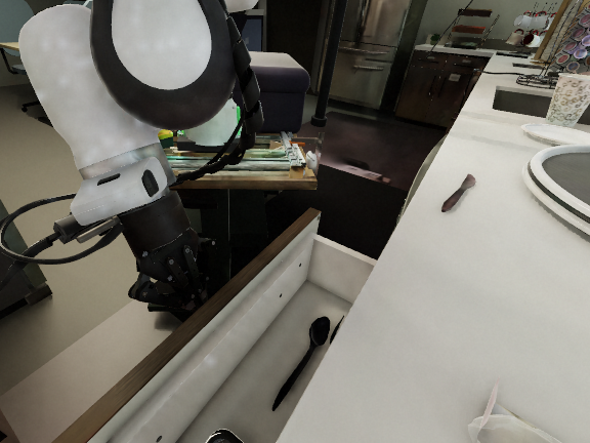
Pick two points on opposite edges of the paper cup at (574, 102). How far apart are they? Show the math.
True span ≈ 13.5 cm
Opposite edges: (568, 125), (583, 75)
Apparent span = √((583 - 568)² + (125 - 75)²) = 52 px
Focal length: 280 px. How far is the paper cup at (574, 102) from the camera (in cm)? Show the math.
Distance from the camera = focal length × true span / apparent span = 280 × 13.5 / 52 = 72.7 cm
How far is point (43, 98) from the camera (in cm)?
25.5
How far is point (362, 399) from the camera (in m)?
0.186
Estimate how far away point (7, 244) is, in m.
1.074
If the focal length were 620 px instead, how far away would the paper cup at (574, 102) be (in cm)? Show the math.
Distance from the camera = focal length × true span / apparent span = 620 × 13.5 / 52 = 161.0 cm
